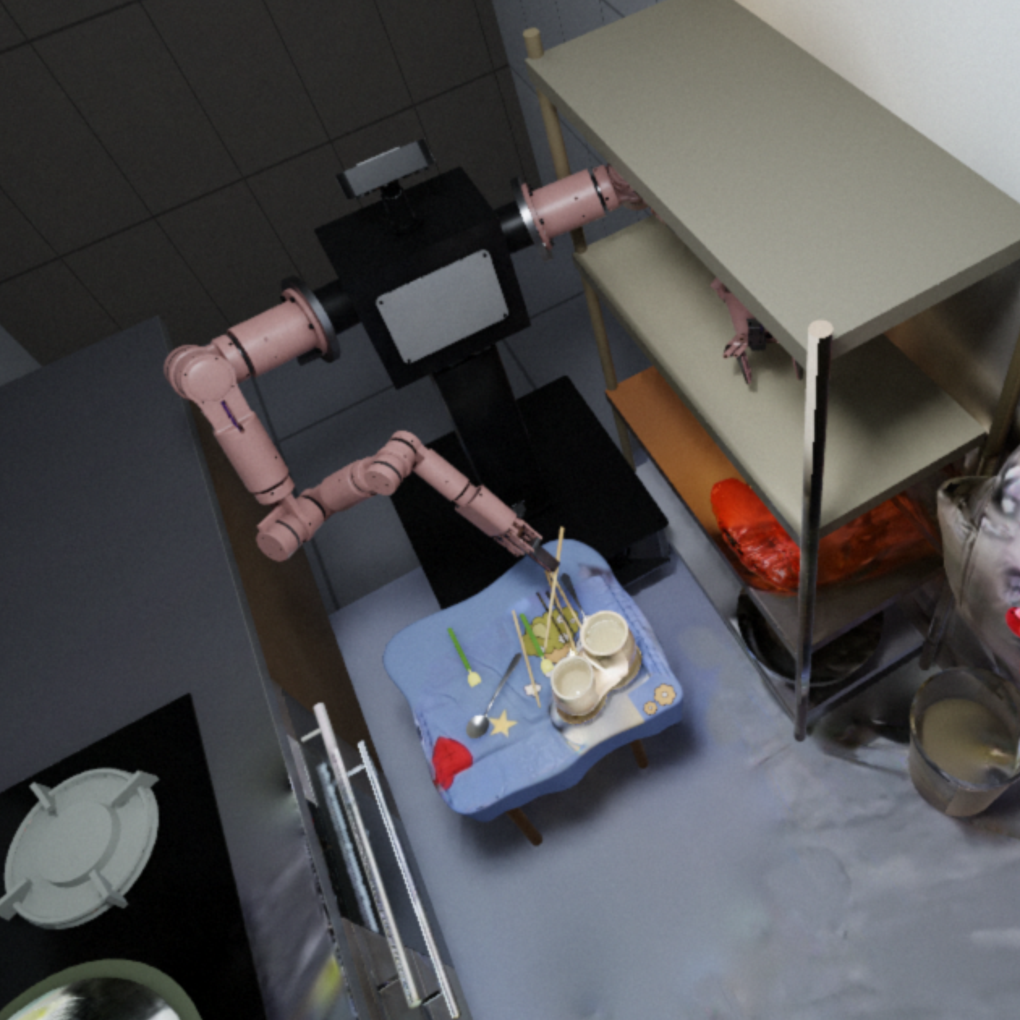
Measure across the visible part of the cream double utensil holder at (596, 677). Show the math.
Real size ≈ 18.8 cm
Edge pixels: (554, 700), (627, 625)
Apparent size = √((627 - 554)² + (700 - 625)²) = 105 px
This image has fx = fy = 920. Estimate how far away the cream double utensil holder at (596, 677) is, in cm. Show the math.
Distance = focal length · real size / apparent size = 920 · 18.8 / 105 = 164.7 cm
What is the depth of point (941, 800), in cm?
193.8
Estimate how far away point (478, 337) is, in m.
1.76
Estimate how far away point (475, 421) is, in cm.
194.6
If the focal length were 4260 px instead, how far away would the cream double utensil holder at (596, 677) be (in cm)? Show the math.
Distance = focal length · real size / apparent size = 4260 · 18.8 / 105 = 762.7 cm
